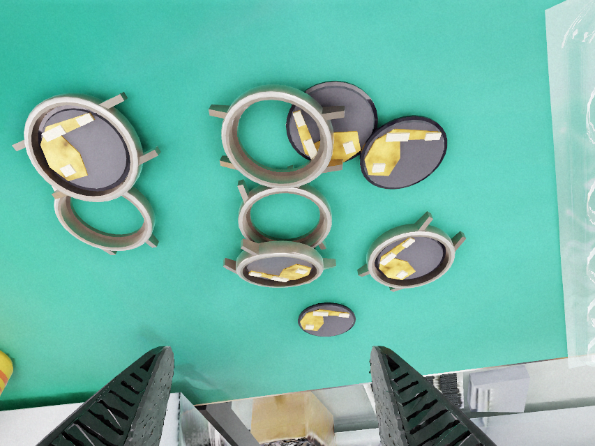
<question>what depth is the metal ring at (72, 221) at
(Unit: mm)</question>
<answer>191 millimeters.</answer>
<question>Can you tell if point (209, 71) is closer to the camera than the dark grey disc at (335, 325)?</question>
<answer>Yes.</answer>
<question>Work out how far point (131, 136) is from the camera's viewpoint. (Unit: mm)</question>
<answer>153 millimeters.</answer>
<question>What's the range from the camera to point (105, 296), in mm?</question>
<answer>238 millimeters.</answer>
<question>What's the camera depth reading for point (393, 77), in mm?</question>
<answer>149 millimeters.</answer>
<question>How far from the camera would you say point (305, 74) is, in mm?</question>
<answer>148 millimeters.</answer>
<question>how far away is point (421, 105) from the camera in this shot
(Unit: mm)</question>
<answer>157 millimeters.</answer>
